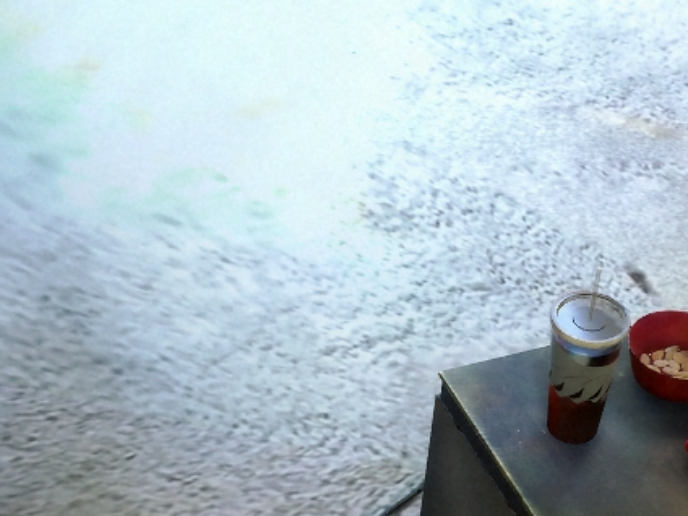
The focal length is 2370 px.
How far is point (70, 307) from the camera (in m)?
3.22
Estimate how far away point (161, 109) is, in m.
3.60
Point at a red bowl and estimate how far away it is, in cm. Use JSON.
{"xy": [667, 323], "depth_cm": 266.6}
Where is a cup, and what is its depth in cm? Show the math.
Pixel: (586, 372)
Edges: (587, 441), (590, 289)
Size in pixels = sqrt((590 - 587)**2 + (441 - 289)**2) = 152 px
Physical size ~ 16.9 cm
Depth = focal length * physical size / size in pixels = 2370 * 16.9 / 152 = 263.5 cm
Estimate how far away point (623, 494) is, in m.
2.49
